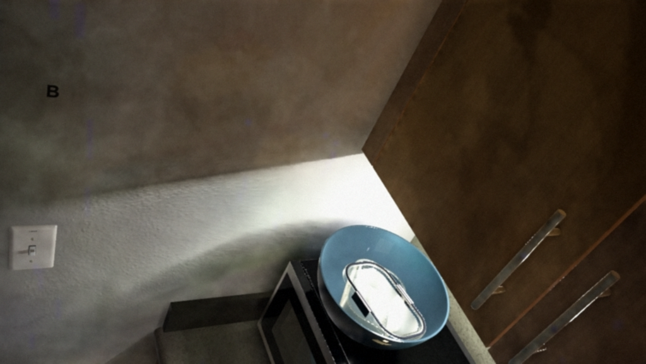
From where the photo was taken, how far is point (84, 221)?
92.0cm

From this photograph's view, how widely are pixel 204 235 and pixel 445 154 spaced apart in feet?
1.711

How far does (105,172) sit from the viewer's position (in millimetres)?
860

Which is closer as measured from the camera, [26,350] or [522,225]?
[522,225]

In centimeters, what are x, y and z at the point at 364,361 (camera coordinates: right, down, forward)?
(8.5, 36.7, 106.0)

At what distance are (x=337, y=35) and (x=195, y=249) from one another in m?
0.545

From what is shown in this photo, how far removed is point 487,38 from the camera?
0.784 m

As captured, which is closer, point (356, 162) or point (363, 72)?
point (363, 72)

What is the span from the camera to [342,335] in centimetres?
108.6

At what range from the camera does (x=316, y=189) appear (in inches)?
43.40

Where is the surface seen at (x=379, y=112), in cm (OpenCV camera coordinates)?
(11.0, -13.5, 100.5)

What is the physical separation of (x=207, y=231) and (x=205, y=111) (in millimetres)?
311

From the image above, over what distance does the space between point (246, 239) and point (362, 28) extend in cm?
52.9

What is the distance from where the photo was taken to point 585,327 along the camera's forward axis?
0.647 meters

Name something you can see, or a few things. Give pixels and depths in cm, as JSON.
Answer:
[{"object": "clear lid", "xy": [404, 323], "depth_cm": 104.9}]

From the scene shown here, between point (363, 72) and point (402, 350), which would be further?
point (402, 350)

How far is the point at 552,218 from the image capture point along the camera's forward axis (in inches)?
25.47

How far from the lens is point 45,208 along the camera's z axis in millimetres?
868
